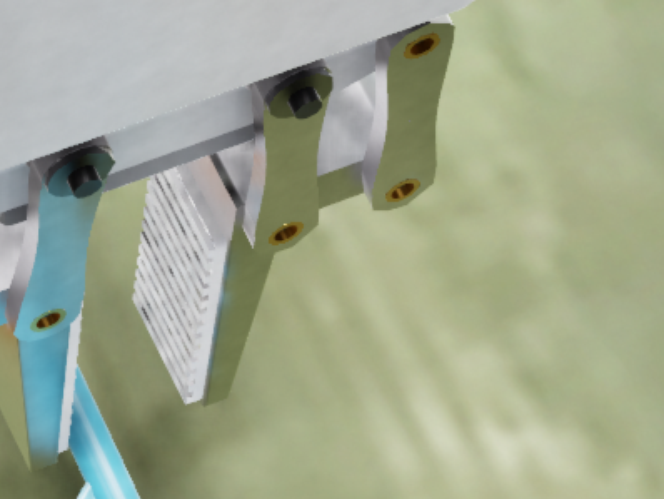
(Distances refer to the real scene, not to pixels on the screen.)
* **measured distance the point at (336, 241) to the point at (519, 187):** 3.6 centimeters
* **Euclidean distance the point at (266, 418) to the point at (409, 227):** 4.8 centimeters
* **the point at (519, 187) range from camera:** 73.8 centimeters
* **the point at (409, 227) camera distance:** 73.1 centimeters
